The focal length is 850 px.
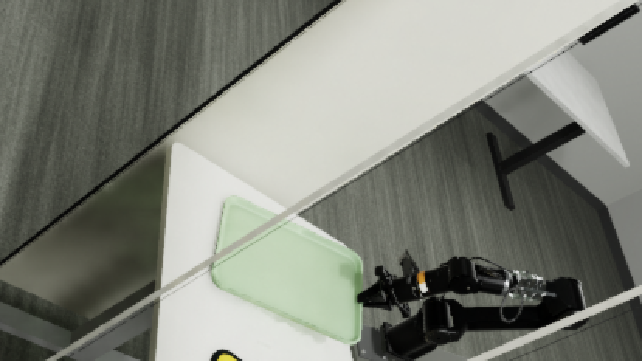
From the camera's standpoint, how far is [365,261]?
3728 millimetres

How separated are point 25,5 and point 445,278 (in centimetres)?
180.0

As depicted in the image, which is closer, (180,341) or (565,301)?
(180,341)

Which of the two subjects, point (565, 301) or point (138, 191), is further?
point (138, 191)

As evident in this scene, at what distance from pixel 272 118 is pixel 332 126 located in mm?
134

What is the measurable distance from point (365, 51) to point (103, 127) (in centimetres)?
139.9

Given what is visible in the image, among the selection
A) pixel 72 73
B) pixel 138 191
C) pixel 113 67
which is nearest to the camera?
pixel 138 191

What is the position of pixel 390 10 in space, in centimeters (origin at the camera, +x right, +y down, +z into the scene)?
(12.9, -32.2, 161.5)

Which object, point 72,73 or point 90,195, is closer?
point 90,195

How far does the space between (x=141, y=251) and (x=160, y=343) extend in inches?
25.82

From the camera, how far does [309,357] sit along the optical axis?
183.1 centimetres

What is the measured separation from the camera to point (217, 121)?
1804mm

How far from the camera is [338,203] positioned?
149.22 inches

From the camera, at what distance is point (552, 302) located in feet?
6.00

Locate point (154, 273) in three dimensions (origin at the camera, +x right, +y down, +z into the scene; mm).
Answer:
(-441, 246, 2212)

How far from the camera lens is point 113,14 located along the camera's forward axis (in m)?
3.17

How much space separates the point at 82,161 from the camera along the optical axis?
2.67 meters

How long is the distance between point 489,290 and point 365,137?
0.42 m

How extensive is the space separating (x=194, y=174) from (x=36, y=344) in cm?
76.1

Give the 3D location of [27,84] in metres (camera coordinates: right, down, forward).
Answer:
(-0.935, -0.306, 2.636)

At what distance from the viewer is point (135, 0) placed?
3.32m

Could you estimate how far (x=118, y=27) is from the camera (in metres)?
3.15

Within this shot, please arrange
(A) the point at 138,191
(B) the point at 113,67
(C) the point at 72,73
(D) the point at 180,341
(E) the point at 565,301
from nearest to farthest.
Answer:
(D) the point at 180,341 < (E) the point at 565,301 < (A) the point at 138,191 < (C) the point at 72,73 < (B) the point at 113,67
